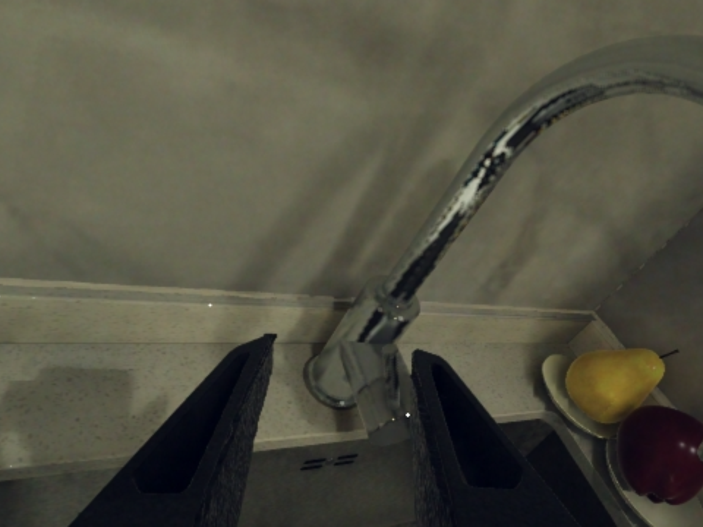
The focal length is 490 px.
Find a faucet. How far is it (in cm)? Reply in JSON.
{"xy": [385, 426], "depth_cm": 31.9}
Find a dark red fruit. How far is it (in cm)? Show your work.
Position in the image: (646, 451)
Endpoints: (664, 406), (664, 502)
Apparent size = 502 - 406 = 96 px
Real size ≈ 8.1 cm
Distance = focal length · real size / apparent size = 490 · 8.1 / 96 = 41.3 cm
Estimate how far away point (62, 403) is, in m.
0.308
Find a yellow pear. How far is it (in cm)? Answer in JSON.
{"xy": [617, 374], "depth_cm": 48.7}
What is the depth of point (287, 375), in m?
0.397
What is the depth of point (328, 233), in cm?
36.2
